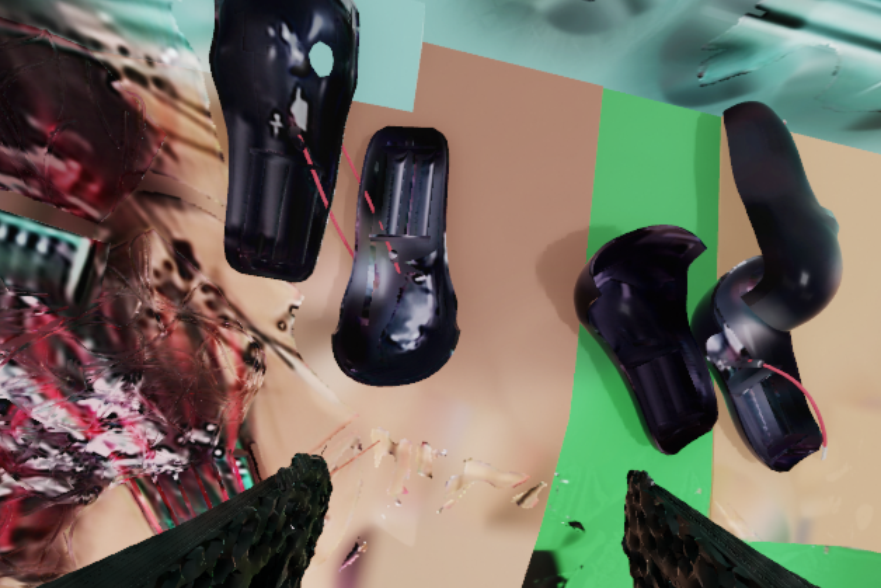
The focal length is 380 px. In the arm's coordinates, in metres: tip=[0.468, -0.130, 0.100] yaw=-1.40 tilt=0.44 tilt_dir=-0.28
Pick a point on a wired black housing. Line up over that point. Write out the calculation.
Wired black housing: pixel (727, 338)
Spot straight below the gripper: (431, 392)
Gap right in the picture ~ 0.200 m
Gap up in the picture ~ 0.041 m
Picture right, in the arm's axes = (cos(yaw), sin(yaw)) = (cos(-1.40), sin(-1.40)) = (0.170, -0.985)
Picture up, in the arm's axes = (-sin(yaw), cos(yaw)) = (0.985, 0.170)
Move = gap right * picture right + gap up * picture up = 0.200 * (0.170, -0.985) + 0.041 * (0.985, 0.170) = (0.074, -0.190) m
Goal = tip + move = (0.468, -0.130) + (0.074, -0.190) = (0.542, -0.320) m
Distance to move = sqrt(0.074**2 + (-0.190)**2) = 0.204 m
Lined up before the move (within 0.02 m)? 0.204 >= 0.02, so no
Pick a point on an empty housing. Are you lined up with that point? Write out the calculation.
Empty housing: pixel (647, 285)
Spot straight below the gripper: (431, 392)
Gap right in the picture ~ 0.134 m
Gap up in the picture ~ 0.072 m
Picture right, in the arm's axes = (cos(yaw), sin(yaw)) = (cos(-1.40), sin(-1.40)) = (0.170, -0.985)
Picture up, in the arm's axes = (-sin(yaw), cos(yaw)) = (0.985, 0.170)
Move = gap right * picture right + gap up * picture up = 0.134 * (0.170, -0.985) + 0.072 * (0.985, 0.170) = (0.094, -0.120) m
Goal = tip + move = (0.468, -0.130) + (0.094, -0.120) = (0.562, -0.250) m
Distance to move = sqrt(0.094**2 + (-0.120)**2) = 0.152 m
Lined up (within 0.02 m)? 0.152 >= 0.02, so no
